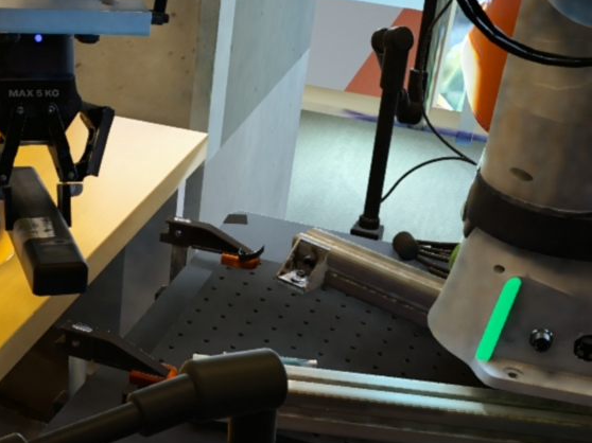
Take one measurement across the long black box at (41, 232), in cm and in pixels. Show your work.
True span: about 4.7 cm
Edges: (12, 244), (65, 223)
Span in the image = sqrt((65 - 12)^2 + (244 - 223)^2) = 57 px
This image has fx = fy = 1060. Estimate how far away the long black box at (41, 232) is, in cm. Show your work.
Depth = focal length * true span / span in the image = 1060 * 4.7 / 57 = 87.4 cm
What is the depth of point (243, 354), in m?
0.600
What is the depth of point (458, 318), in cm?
86.7
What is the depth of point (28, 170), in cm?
98.1
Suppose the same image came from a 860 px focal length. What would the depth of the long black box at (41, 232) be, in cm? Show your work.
Depth = focal length * true span / span in the image = 860 * 4.7 / 57 = 70.9 cm
